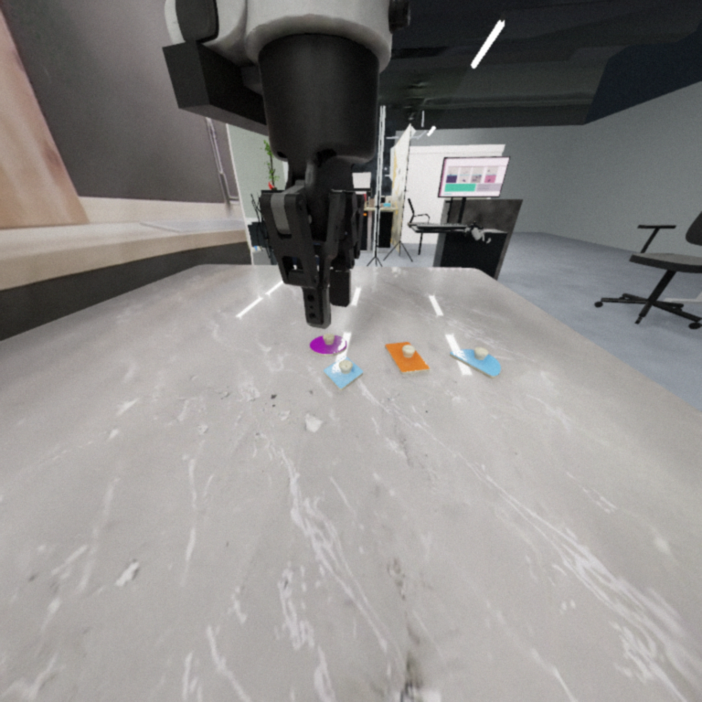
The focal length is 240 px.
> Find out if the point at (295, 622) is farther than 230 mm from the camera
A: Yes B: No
B
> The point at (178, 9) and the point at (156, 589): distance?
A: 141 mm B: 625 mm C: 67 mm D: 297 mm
D
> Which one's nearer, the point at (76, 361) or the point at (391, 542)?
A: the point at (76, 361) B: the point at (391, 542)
B
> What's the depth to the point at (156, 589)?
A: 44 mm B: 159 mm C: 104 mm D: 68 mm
C
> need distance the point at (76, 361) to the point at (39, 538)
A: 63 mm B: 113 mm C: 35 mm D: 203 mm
D
